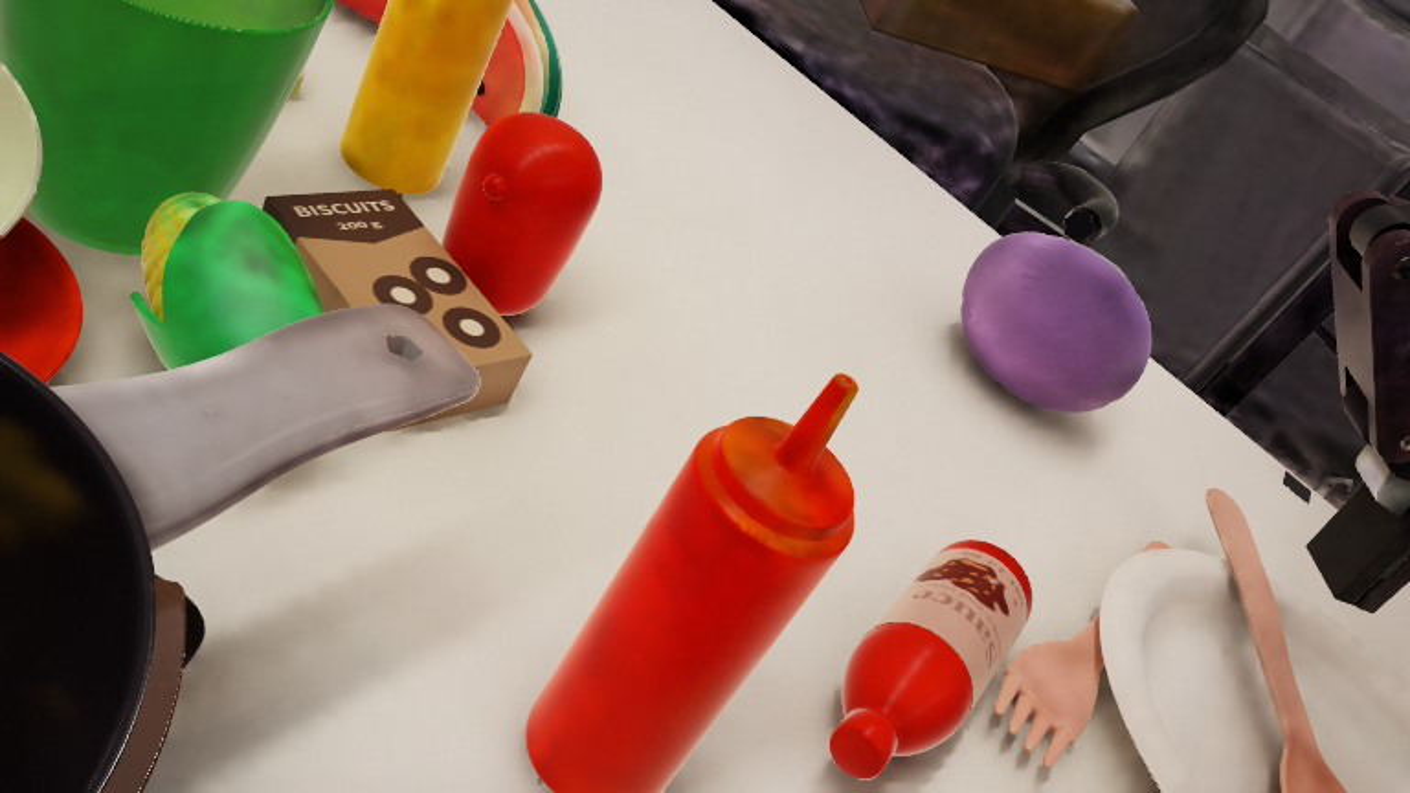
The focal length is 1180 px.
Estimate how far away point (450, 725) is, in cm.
26.0
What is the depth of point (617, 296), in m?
0.42
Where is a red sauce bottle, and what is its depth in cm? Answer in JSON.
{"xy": [724, 509], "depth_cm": 21.2}
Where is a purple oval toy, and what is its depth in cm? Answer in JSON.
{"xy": [1038, 285], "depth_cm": 46.7}
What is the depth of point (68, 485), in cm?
17.2
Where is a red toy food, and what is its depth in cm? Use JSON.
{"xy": [496, 202], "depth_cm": 34.3}
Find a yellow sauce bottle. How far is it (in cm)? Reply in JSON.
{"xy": [402, 156], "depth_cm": 39.0}
